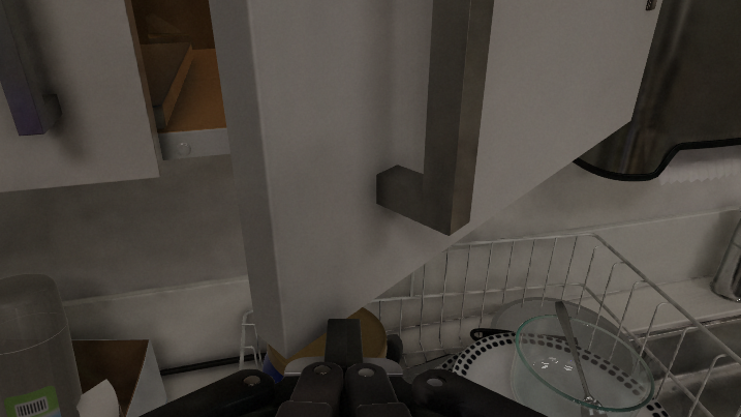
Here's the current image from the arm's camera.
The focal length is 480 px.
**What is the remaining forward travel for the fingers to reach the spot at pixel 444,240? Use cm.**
The spot at pixel 444,240: 4.7 centimetres.

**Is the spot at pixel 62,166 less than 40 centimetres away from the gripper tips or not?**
yes

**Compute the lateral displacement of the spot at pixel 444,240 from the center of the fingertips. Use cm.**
Looks like 4.7 centimetres to the right.

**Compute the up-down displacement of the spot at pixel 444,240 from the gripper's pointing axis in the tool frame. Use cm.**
Around 2.9 centimetres up, I think.

